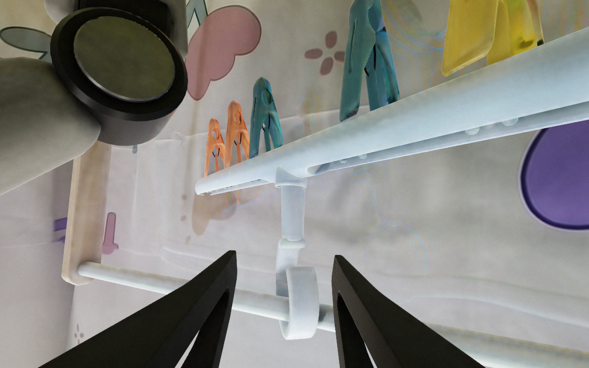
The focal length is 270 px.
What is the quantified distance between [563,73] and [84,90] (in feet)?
0.590

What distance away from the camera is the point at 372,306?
0.071 metres

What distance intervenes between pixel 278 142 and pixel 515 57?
16.1 cm

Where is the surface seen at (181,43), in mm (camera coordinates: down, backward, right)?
(-108, -210, -87)

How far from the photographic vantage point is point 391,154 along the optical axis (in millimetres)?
120

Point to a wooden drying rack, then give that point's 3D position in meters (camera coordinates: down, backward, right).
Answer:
(93, 194), at (0.010, -0.265, -0.197)

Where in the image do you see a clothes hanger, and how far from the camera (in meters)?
(553, 85), 0.065 meters

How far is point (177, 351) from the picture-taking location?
0.060m

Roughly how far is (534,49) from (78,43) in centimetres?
17.9

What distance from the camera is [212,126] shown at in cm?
29.1

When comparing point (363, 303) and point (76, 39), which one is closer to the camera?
point (363, 303)

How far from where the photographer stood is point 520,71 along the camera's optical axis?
0.229 feet

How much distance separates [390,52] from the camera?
0.426 ft

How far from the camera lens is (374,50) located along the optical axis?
13.6 cm

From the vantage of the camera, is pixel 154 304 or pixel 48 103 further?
pixel 48 103

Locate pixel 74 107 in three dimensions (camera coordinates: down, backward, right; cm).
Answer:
(-3.8, -13.4, -10.9)

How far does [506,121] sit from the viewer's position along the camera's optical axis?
7.9cm

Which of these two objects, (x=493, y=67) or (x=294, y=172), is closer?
(x=493, y=67)
